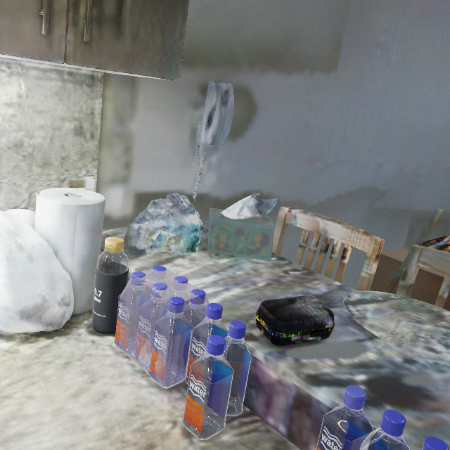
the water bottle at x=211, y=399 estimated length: 18.2 centimeters
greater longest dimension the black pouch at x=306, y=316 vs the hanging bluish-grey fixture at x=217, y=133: the hanging bluish-grey fixture
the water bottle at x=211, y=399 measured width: 7.4 centimeters
